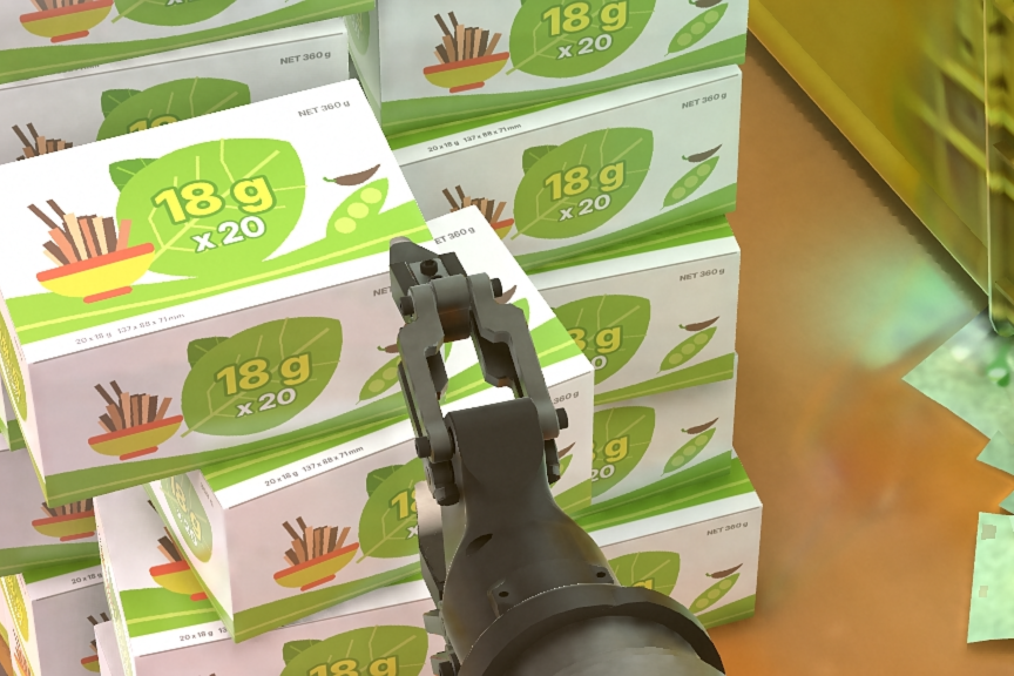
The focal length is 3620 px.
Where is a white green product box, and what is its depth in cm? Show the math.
Location: (124, 257)
Endpoints: (168, 124), (255, 454)
Apparent span = √((255 - 168)² + (454 - 124)²) = 341 px
True span ≈ 11.5 cm
Depth = focal length × true span / apparent span = 3620 × 11.5 / 341 = 122.1 cm
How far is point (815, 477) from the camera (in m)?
1.585
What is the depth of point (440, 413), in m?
1.011
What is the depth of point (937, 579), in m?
1.544
